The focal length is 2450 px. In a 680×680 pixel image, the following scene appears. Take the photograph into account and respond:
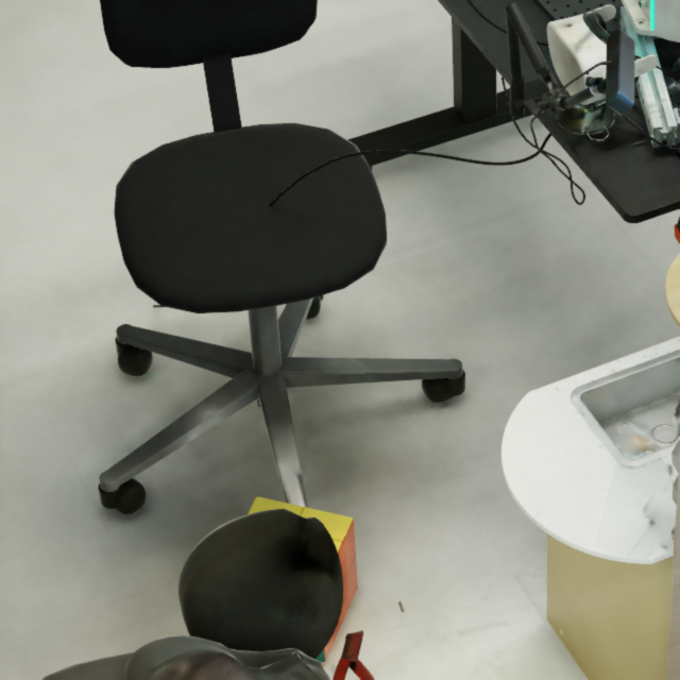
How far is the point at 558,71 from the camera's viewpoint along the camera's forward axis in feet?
12.897

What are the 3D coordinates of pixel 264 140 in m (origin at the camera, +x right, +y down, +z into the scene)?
(-0.134, -0.352, 4.326)

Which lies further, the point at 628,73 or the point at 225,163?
the point at 225,163

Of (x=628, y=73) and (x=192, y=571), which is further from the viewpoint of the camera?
(x=192, y=571)

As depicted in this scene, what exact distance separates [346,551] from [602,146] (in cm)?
80.3

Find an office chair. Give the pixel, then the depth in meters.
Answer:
[168, 221], 4.177 meters

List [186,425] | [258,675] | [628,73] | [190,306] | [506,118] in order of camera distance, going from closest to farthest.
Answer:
[628,73], [258,675], [190,306], [186,425], [506,118]

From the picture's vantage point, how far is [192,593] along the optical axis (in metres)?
3.856

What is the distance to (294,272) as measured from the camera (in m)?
4.079

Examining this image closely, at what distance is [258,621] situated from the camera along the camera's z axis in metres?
3.880

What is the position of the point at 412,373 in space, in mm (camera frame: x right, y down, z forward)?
(133, 61, 4459)

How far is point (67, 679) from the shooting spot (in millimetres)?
3891

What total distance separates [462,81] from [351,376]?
81.6 centimetres

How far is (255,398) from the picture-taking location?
14.420 feet

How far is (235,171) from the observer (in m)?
4.260

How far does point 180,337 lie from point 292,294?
52.4 cm

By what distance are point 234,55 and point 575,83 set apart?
2.478 ft

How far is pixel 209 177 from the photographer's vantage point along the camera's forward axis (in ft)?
13.949
